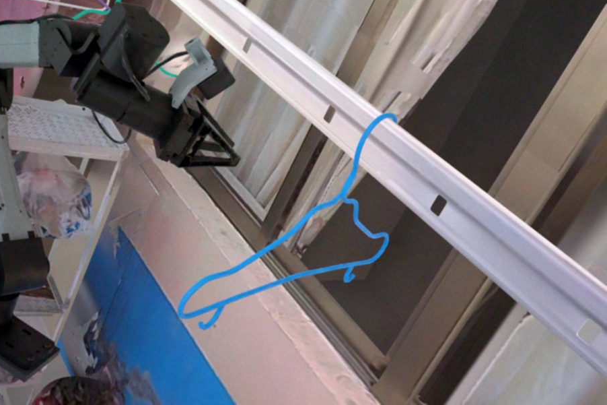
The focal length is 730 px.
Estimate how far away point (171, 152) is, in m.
0.86
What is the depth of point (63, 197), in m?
1.77
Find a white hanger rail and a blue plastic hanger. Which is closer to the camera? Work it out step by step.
White hanger rail: at (490, 233), depth ≈ 69.7 cm
Blue plastic hanger: at (296, 228), depth ≈ 79.3 cm
Compare the depths: 69.7 < 79.3
Closer: white hanger rail
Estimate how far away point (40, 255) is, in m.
1.01
